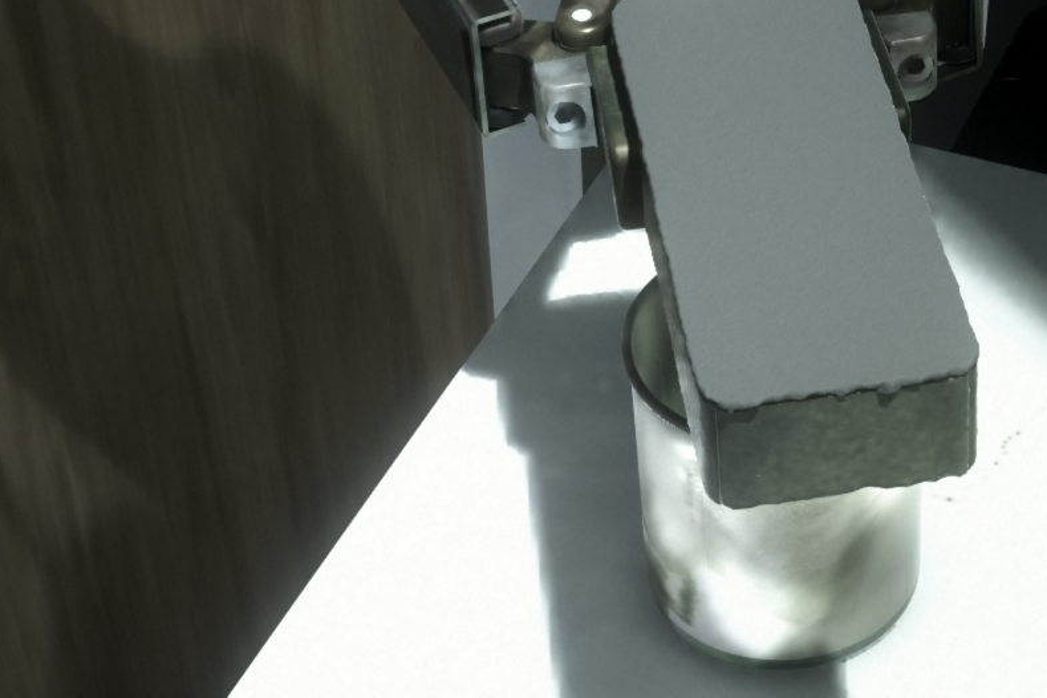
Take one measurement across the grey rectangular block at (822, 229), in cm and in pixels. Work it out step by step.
Actual span ≈ 5.4 cm
Opposite edges: (654, 267), (928, 206)
Apparent span = √((928 − 654)² + (267 − 206)²) = 281 px
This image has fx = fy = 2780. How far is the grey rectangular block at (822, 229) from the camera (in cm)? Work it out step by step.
Distance = focal length × actual span ÷ apparent span = 2780 × 5.4 ÷ 281 = 53.4 cm
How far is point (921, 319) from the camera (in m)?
0.498
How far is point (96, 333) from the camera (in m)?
1.312
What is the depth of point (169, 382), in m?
1.391
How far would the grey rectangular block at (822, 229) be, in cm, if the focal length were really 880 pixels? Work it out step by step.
Distance = focal length × actual span ÷ apparent span = 880 × 5.4 ÷ 281 = 16.9 cm
